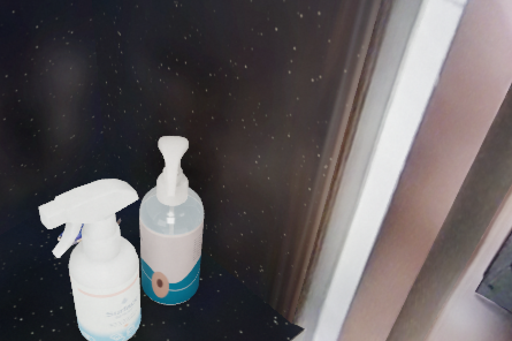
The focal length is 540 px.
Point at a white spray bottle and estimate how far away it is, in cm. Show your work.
Pixel: (99, 293)
Opposite edges: (73, 294), (138, 289)
Span in pixels = sqrt((138 - 73)^2 + (294 - 289)^2) = 65 px
True span ≈ 6.1 cm
Distance from the camera = focal length * true span / span in pixels = 540 * 6.1 / 65 = 50.7 cm
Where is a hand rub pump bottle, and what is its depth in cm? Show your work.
Pixel: (173, 266)
Opposite edges: (140, 245), (201, 245)
Span in pixels = 201 - 140 = 61 px
True span ≈ 6.3 cm
Distance from the camera = focal length * true span / span in pixels = 540 * 6.3 / 61 = 55.8 cm
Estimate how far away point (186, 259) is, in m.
0.558
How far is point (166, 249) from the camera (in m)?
0.541
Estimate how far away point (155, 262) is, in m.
0.558
